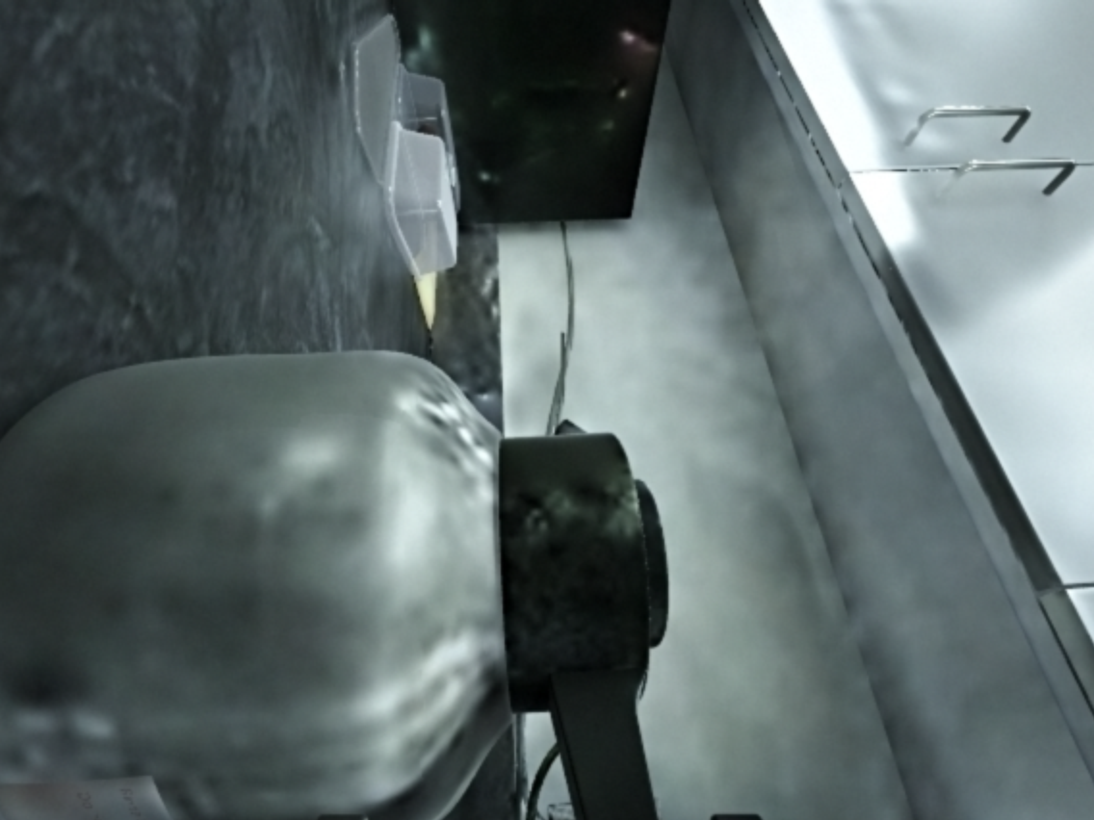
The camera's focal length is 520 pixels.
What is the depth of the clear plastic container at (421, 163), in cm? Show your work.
True size ≈ 24.7 cm
Opposite edges: (421, 75), (421, 280)
Apparent size = 280 − 75 = 205 px
Depth = focal length × true size ÷ apparent size = 520 × 24.7 ÷ 205 = 62.7 cm
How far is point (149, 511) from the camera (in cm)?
11.6
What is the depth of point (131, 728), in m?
0.11
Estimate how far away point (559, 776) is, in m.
0.54
